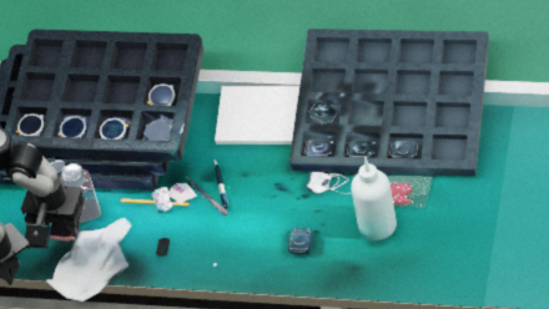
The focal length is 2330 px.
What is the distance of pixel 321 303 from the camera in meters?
4.253

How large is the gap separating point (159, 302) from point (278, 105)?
88.0 cm

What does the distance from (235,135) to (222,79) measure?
0.133m

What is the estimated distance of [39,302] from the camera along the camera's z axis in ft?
16.395

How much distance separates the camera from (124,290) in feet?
14.228

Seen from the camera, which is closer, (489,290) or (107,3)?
(489,290)

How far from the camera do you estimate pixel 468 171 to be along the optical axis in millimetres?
4353

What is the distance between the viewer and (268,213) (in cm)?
438.6

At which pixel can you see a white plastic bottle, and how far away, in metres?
[379, 212], 4.247 metres

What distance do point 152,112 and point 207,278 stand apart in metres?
0.348

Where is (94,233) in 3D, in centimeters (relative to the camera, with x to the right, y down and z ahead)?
(-34.1, 15.0, 441.1)

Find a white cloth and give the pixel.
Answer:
[86,280]

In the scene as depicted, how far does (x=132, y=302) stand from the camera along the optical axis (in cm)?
525.4

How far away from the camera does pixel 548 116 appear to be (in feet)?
14.571

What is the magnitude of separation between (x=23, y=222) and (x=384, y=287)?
72.7cm

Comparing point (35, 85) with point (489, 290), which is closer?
point (489, 290)

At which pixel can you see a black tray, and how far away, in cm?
[75,59], 454.2 cm

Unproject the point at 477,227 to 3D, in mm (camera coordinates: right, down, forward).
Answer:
(374, 135, 4292)

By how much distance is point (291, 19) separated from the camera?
467.9cm

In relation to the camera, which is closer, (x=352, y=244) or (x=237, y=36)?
(x=352, y=244)
